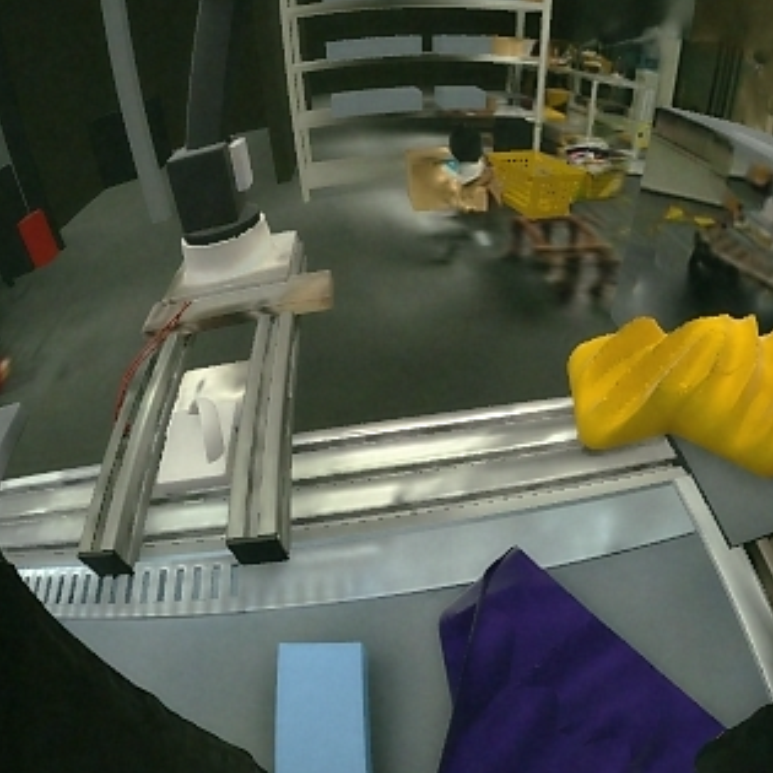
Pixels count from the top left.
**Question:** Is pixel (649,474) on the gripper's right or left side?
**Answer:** right

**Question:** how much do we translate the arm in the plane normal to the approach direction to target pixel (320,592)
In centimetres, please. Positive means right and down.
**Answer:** (-7.5, -0.2)

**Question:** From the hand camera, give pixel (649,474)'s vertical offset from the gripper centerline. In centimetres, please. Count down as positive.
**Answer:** -6.8

